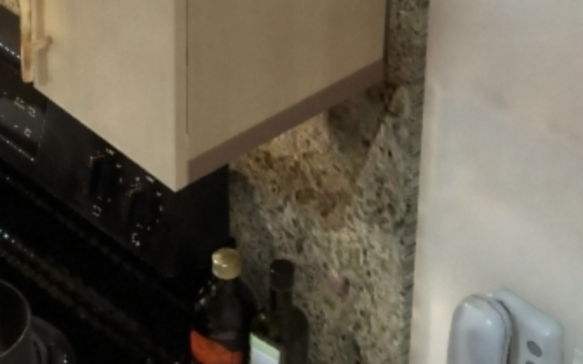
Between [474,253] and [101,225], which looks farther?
[101,225]

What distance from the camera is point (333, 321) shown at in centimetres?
345.1

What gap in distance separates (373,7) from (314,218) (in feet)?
1.261

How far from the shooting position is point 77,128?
3.538 m

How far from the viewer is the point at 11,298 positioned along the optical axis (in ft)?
11.520

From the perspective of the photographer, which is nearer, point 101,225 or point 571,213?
point 571,213

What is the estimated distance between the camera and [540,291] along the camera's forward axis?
10.337ft

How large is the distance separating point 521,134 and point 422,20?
162 mm

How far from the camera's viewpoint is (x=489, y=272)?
3.205m

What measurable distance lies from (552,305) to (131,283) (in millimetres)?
656

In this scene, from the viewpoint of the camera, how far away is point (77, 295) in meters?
3.668

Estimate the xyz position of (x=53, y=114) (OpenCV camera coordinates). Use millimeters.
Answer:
(-292, -83, 3566)

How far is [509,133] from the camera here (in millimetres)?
3078

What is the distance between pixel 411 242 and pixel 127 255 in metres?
0.466

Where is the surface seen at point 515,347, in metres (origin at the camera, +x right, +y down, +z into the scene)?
(0.246, 0.181, 3.184)

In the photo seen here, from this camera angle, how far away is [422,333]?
3351mm
